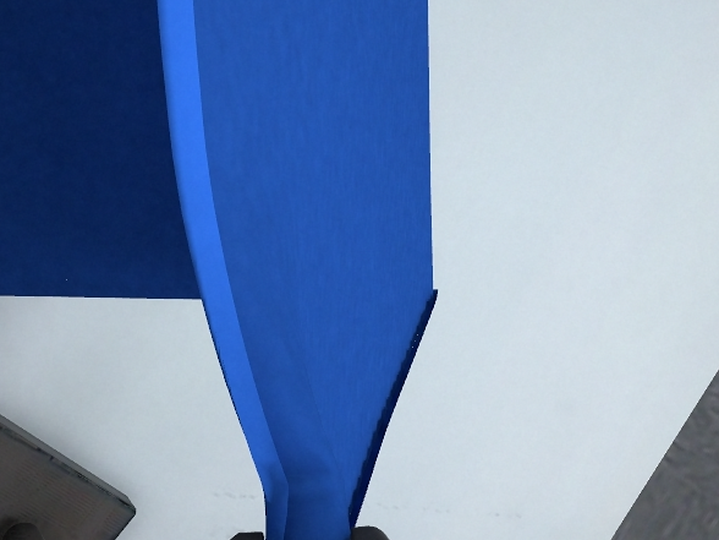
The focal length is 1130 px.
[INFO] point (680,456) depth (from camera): 72.9 inches
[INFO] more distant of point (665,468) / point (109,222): Point (665,468)
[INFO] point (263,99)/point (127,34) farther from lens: Point (127,34)
